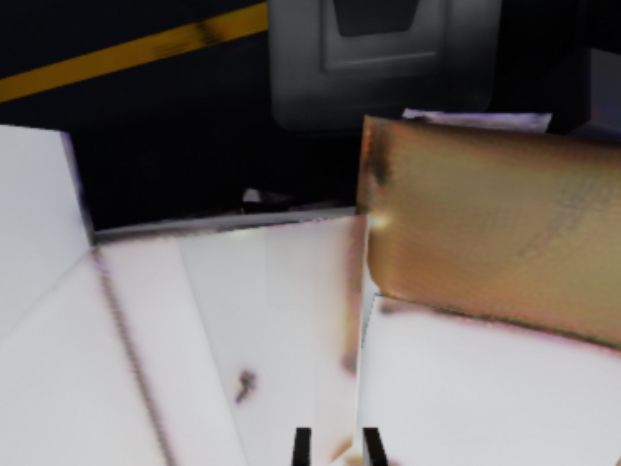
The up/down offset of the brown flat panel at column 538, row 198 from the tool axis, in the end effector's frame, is 5 inches up.
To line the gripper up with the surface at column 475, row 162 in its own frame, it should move 4 inches right and 6 inches up.
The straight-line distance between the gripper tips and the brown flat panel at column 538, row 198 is 8 inches.
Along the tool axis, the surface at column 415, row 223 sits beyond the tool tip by 3 inches.
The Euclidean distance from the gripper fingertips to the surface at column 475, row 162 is 8 inches.
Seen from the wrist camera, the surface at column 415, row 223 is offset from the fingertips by 3 inches right.
